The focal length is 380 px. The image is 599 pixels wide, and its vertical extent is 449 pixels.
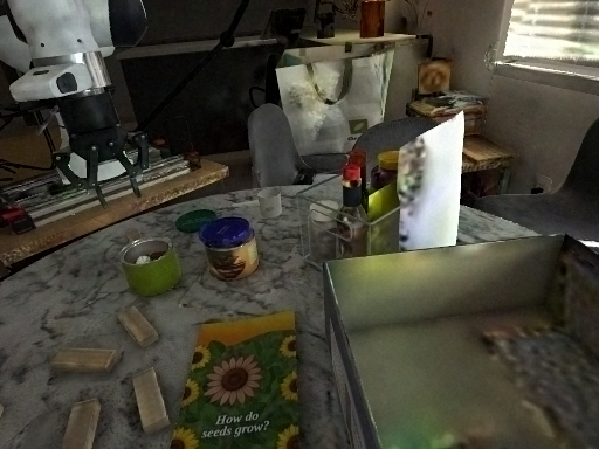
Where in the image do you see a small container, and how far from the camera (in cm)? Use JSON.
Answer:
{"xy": [222, 262], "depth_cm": 59.7}

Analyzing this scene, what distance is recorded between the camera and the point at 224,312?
55.2cm

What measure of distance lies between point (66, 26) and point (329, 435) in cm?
58.0

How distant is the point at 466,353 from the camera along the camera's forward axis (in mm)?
454

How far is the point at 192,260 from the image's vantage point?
0.68 metres

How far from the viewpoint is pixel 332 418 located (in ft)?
1.31

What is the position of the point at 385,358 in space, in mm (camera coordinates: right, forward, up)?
(104, 456, -162)

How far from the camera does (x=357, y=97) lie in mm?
1791

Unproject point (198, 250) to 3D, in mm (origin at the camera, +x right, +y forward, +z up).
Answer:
(-188, 703, -49)

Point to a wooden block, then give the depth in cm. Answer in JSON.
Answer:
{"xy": [143, 329], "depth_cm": 51.3}

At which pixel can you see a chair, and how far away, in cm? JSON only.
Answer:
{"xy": [262, 131], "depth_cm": 145.6}

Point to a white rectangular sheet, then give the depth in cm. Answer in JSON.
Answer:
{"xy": [420, 202], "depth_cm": 51.7}

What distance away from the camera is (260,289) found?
592 mm

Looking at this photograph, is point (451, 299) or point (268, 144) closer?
point (451, 299)

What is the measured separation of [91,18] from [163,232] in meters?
0.39

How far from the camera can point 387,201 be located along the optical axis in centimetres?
54.4

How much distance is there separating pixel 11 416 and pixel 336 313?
0.39m

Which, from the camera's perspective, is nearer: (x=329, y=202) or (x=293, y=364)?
(x=293, y=364)

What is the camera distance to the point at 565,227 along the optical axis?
3.940 ft

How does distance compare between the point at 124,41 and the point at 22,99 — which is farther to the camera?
the point at 124,41

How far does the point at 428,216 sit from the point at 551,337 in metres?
0.21
